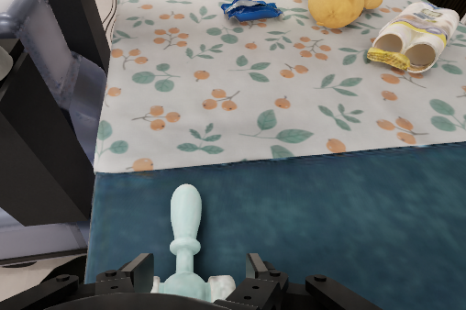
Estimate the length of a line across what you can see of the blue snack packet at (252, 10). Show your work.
True span: about 11.0 cm
Endpoints: (223, 3), (276, 17)
Apparent span = sqrt((276 - 223)^2 + (17 - 3)^2) = 55 px
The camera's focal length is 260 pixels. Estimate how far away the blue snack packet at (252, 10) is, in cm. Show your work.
Depth = focal length * true span / apparent span = 260 * 11.0 / 55 = 52.0 cm
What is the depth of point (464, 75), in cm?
42.9
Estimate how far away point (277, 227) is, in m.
0.26
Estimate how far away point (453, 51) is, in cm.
47.5
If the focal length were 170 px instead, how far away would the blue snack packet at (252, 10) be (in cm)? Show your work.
Depth = focal length * true span / apparent span = 170 * 11.0 / 55 = 34.0 cm
